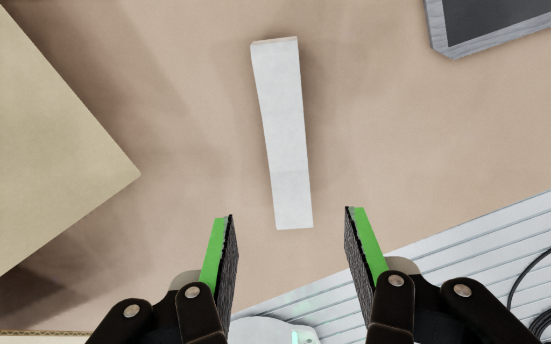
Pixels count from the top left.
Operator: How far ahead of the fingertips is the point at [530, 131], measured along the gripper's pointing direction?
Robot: 76 millimetres
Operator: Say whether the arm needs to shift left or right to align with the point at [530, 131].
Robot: Right
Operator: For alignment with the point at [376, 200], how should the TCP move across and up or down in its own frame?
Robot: Right 67 millimetres and down 36 millimetres
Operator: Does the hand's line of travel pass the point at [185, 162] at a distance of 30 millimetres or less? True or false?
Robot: False
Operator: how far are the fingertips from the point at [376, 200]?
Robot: 110 millimetres
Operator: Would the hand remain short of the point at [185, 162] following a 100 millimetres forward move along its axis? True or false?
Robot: False
